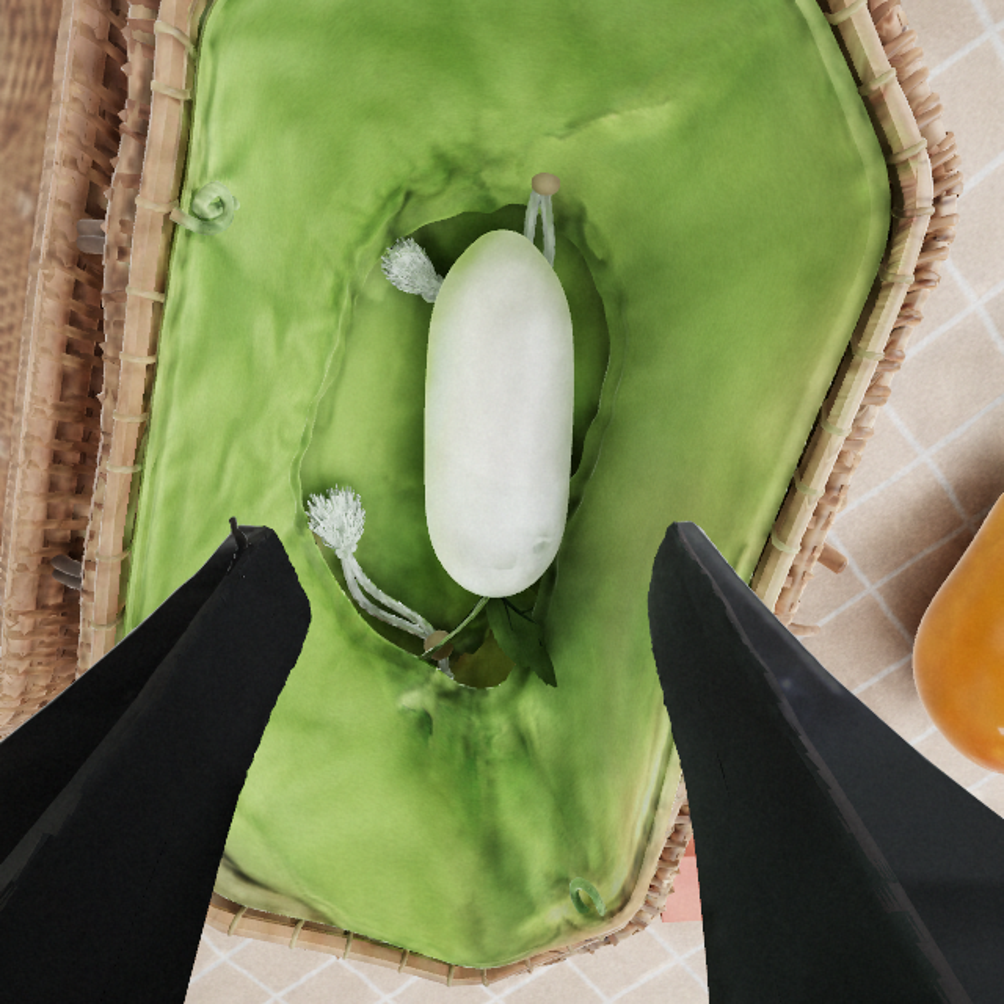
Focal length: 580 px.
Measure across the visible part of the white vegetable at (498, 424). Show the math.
Physical size ≈ 14.0 cm
Edge pixels: (492, 633), (504, 230)
Size in pixels = √((504 - 492)² + (633 - 230)²) = 403 px
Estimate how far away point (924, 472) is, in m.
0.241
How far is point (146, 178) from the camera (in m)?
0.108
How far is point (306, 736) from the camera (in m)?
0.199
